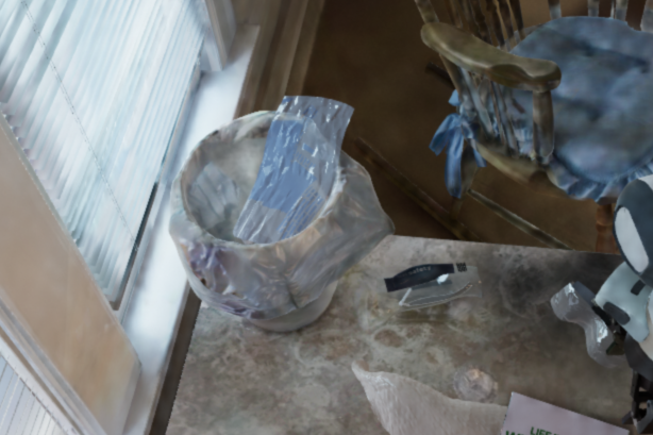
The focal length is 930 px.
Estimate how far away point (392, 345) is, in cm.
134.9
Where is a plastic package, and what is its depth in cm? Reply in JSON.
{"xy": [450, 285], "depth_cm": 133.9}
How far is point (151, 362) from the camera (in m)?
1.439
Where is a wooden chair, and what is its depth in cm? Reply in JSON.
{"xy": [487, 62], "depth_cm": 148.9}
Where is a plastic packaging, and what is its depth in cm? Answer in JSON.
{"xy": [297, 136], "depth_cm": 120.6}
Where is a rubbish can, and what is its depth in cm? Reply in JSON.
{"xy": [207, 176], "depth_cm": 128.2}
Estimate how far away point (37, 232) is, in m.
1.084
